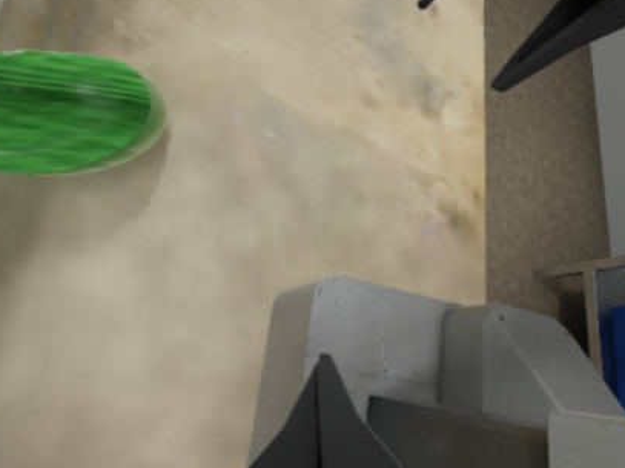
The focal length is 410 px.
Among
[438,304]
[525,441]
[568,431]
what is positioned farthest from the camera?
[438,304]

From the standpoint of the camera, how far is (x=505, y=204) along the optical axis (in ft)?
4.351

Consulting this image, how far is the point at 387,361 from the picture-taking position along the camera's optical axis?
692 mm

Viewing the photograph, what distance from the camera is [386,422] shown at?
60.7 cm

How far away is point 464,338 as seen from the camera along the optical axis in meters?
0.703

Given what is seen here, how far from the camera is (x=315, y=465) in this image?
64 millimetres

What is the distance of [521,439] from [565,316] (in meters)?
1.127

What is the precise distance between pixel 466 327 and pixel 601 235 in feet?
3.960

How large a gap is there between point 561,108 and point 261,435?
166.4 cm

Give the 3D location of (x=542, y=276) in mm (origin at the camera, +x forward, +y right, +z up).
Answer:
(1275, 744, -141)

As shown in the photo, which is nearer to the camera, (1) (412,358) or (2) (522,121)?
(1) (412,358)

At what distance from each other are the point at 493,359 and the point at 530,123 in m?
1.170

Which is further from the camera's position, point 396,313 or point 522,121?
point 522,121

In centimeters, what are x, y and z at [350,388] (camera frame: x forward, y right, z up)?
(65.1, 6.5, -25.5)

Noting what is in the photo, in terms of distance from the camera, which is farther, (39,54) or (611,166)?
(611,166)

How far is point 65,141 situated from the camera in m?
0.554

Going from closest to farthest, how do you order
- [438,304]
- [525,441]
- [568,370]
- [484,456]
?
[525,441]
[484,456]
[568,370]
[438,304]

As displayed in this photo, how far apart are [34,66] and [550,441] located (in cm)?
74.3

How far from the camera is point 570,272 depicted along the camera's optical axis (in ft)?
3.930

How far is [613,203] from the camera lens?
5.204 feet

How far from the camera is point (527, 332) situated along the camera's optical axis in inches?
26.56

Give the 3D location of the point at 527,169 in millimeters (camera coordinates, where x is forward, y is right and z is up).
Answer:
(1424, 768, 225)
